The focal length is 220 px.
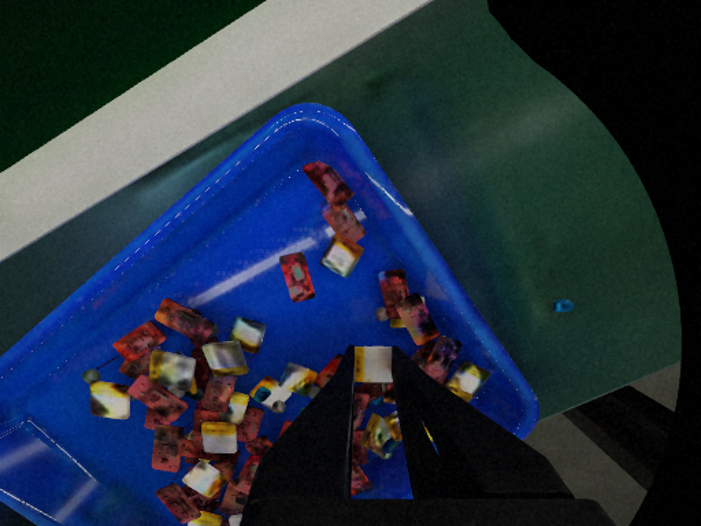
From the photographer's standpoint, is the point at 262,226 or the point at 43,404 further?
the point at 43,404

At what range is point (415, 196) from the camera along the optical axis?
0.14 meters

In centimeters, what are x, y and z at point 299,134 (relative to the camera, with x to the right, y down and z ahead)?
(-2.6, -6.4, 11.1)

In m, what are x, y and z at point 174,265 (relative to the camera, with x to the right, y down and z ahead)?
(-0.112, 0.001, 0.141)

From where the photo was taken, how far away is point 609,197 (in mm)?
145

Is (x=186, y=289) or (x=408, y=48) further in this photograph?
(x=186, y=289)

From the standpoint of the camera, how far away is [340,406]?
0.222 ft

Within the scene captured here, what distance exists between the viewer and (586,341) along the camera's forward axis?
0.17 meters

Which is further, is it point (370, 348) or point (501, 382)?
point (501, 382)

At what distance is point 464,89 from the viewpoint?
131 mm

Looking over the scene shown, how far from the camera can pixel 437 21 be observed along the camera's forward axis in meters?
0.12

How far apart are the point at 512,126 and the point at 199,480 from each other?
1.001 feet

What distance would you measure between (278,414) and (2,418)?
19.5 cm

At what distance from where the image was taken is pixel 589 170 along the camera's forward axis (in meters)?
0.14

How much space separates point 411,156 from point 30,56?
225 millimetres

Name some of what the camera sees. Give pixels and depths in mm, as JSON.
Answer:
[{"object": "white yellow rounded rectangle", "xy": [204, 484], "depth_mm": 150}]

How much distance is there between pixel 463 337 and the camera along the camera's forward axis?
0.491 ft

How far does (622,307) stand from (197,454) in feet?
1.10
